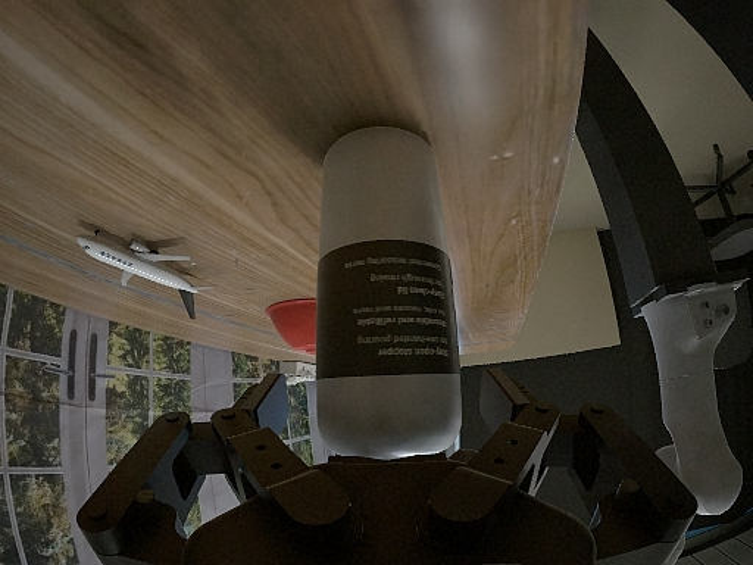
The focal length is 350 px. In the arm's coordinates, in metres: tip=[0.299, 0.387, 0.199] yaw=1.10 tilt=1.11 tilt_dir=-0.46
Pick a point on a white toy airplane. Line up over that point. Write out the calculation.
White toy airplane: pixel (106, 253)
Where the gripper would land: (376, 173)
Gap right in the image: about -0.224 m
Gap up in the image: about -0.045 m
Image right, in the arm's axes = (cos(yaw), sin(yaw)) = (cos(1.10), sin(1.10)) = (0.454, 0.891)
Image up, in the arm's axes = (-sin(yaw), cos(yaw)) = (-0.891, 0.454)
Move = gap right * image right + gap up * image up = -0.224 * (0.454, 0.891) + (-0.045) * (-0.891, 0.454) = (-0.062, -0.220) m
Target = tip + move = (0.299, 0.387) + (-0.062, -0.220) = (0.237, 0.167) m
Distance to move = sqrt((-0.062)^2 + (-0.220)^2) = 0.229 m
Already lined up (within 0.02 m)? 0.229 >= 0.02, so no
